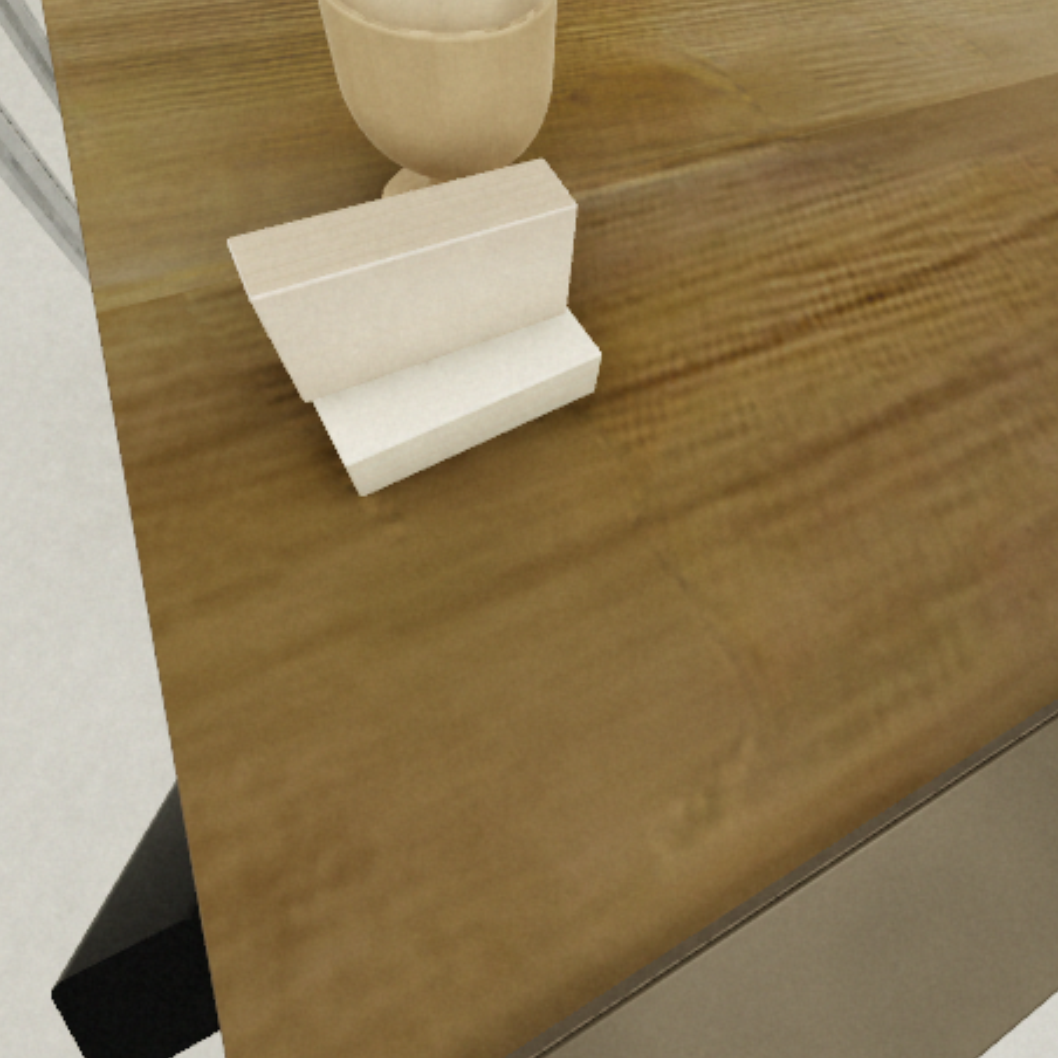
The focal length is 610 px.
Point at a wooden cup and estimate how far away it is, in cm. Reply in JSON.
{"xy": [417, 122], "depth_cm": 12.5}
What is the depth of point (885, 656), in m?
0.13
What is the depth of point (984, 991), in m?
0.10
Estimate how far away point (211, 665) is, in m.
0.11
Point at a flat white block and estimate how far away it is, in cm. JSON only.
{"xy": [481, 385], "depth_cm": 13.0}
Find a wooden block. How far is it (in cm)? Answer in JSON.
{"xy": [450, 298], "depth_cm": 11.9}
